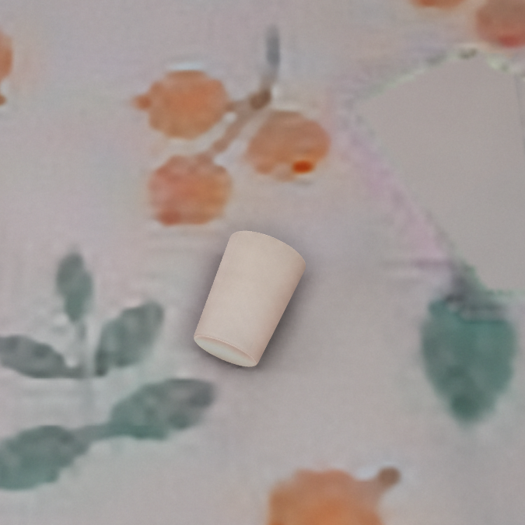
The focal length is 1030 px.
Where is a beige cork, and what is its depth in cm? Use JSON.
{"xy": [252, 303], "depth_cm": 23.0}
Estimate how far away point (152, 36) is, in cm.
28.2
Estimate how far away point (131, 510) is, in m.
0.23
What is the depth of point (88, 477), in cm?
23.5
